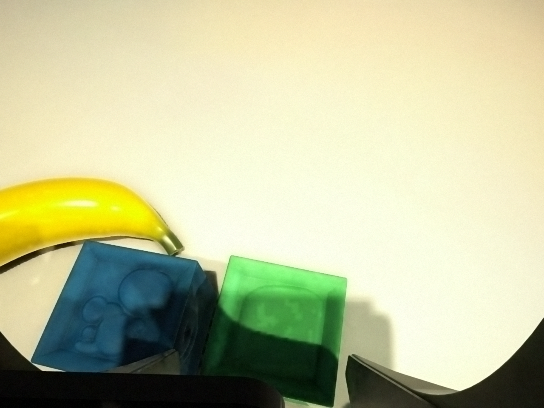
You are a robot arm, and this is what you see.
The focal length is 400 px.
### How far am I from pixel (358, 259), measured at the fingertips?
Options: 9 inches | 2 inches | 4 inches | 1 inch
4 inches

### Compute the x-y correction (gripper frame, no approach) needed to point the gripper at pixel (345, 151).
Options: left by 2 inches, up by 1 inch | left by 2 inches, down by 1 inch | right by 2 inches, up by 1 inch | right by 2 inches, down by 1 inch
right by 2 inches, up by 1 inch

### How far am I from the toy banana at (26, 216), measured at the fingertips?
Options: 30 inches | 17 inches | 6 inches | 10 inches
6 inches

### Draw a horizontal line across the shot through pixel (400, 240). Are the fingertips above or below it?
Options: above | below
below

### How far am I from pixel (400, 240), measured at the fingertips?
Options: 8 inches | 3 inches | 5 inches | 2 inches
5 inches

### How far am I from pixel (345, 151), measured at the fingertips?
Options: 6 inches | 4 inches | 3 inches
6 inches

